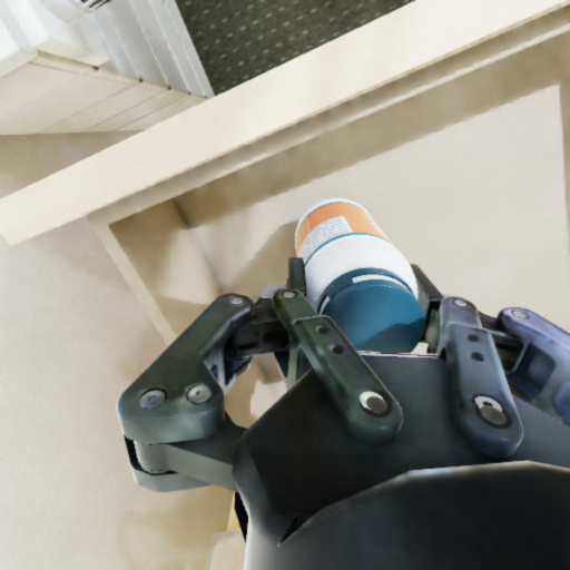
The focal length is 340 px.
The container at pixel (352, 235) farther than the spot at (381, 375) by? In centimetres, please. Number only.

5.7

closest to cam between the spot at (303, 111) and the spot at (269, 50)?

spot at (303, 111)

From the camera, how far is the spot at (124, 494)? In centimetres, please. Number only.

29.4

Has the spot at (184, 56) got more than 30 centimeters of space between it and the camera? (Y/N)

Y.

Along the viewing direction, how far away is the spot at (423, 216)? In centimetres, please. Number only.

24.7

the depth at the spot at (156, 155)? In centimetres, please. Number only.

13.2

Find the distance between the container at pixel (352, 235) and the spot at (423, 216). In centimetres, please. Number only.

12.7

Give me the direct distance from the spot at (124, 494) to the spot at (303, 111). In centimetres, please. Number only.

33.1

